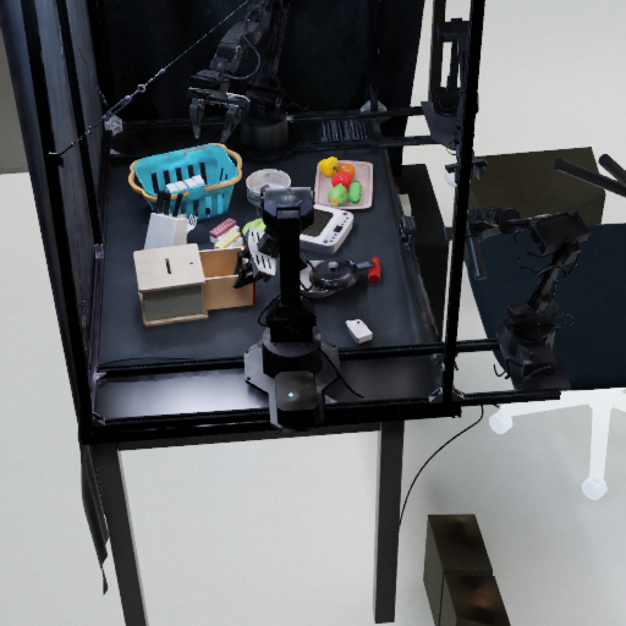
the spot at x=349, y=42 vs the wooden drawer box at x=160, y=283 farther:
The spot at x=349, y=42
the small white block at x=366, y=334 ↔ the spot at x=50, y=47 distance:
0.90 m
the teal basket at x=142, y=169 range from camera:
3.05 m
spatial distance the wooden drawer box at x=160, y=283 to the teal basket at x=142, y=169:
0.48 m
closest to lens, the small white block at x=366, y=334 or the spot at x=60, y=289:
The spot at x=60, y=289
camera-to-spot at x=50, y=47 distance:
2.41 m
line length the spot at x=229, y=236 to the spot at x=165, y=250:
0.22 m
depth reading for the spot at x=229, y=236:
2.94 m
